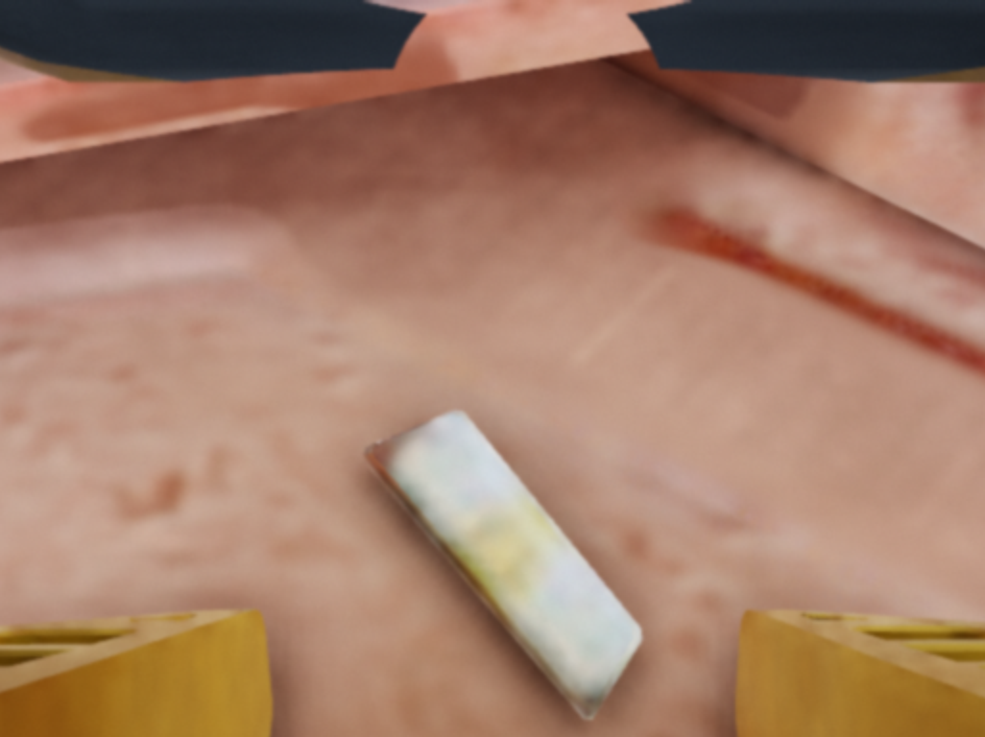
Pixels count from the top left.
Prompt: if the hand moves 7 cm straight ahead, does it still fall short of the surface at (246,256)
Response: nope

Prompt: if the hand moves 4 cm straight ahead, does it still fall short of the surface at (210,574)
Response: nope

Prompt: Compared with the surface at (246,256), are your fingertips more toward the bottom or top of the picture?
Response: bottom

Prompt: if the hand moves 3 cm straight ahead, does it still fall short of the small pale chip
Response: nope

